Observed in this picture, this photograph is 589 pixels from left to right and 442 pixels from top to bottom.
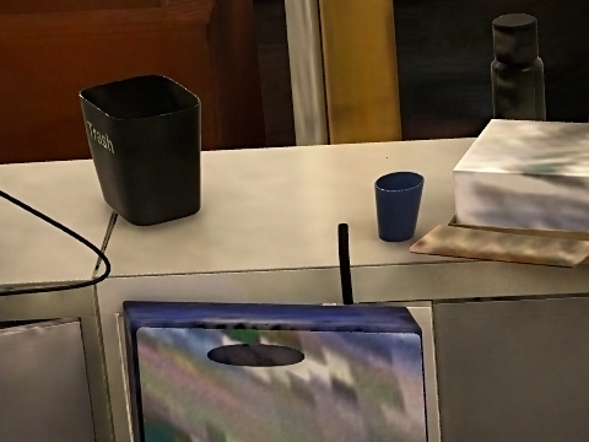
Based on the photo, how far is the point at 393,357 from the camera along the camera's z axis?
11.047 feet

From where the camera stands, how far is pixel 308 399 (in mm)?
3408

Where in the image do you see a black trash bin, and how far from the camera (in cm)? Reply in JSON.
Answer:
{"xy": [124, 118], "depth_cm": 376.4}

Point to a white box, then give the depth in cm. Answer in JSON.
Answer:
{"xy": [514, 186], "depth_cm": 340.1}

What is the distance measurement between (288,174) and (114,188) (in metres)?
0.284

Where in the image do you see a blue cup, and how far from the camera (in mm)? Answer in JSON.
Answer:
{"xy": [399, 208], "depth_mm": 3501}

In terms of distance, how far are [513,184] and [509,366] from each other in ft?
0.892

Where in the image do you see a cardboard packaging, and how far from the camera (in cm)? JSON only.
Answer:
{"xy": [475, 242], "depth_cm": 341.4}

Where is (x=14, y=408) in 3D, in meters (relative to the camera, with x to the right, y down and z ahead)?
(-0.391, 0.261, 3.551)

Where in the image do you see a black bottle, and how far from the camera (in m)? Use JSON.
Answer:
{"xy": [514, 73], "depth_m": 3.681}

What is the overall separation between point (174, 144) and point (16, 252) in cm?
27.2

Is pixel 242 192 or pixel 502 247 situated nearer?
pixel 502 247

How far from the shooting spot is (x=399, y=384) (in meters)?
3.373

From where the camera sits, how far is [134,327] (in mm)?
3447

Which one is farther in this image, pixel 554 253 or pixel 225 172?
pixel 225 172

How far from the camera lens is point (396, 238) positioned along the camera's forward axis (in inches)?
138.74

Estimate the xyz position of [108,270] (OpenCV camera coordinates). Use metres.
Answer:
(-0.232, 0.062, 3.181)

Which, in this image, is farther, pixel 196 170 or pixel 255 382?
pixel 196 170

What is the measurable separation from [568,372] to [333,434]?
348mm

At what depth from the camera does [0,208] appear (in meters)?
3.774

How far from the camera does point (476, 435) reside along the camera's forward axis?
355.7cm

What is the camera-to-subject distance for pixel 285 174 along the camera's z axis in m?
3.802
